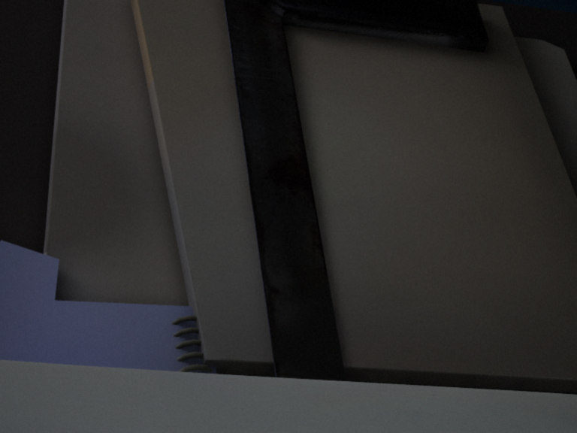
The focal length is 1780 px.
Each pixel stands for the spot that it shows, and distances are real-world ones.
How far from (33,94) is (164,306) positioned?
0.187 metres

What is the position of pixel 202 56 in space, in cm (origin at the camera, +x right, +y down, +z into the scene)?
(-5.0, -9.4, 103.7)

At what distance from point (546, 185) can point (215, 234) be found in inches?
8.48

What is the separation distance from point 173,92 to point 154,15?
7.3cm

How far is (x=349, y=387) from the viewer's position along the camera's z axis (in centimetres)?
59.0

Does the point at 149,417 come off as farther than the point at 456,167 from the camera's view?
No

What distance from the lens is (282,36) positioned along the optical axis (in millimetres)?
1064

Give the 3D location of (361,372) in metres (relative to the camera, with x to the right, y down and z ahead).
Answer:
(0.036, 0.077, 0.883)

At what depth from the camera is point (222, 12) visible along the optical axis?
3.530 feet

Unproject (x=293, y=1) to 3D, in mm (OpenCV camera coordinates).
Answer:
(3, -131, 1083)

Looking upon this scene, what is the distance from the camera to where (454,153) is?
3.375 feet

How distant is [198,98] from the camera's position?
1.007 metres

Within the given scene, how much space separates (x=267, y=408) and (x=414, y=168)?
0.468 metres

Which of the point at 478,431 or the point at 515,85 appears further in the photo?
the point at 515,85

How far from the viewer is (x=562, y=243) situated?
992 mm

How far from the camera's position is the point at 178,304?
0.898 metres

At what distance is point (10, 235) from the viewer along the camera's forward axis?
919 millimetres

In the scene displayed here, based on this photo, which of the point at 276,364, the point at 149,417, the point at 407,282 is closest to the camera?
the point at 149,417

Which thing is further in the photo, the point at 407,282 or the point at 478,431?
the point at 407,282

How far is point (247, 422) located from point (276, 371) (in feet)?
1.044

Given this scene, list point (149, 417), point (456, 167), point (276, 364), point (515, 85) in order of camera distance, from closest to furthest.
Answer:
1. point (149, 417)
2. point (276, 364)
3. point (456, 167)
4. point (515, 85)

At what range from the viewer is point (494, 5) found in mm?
1160
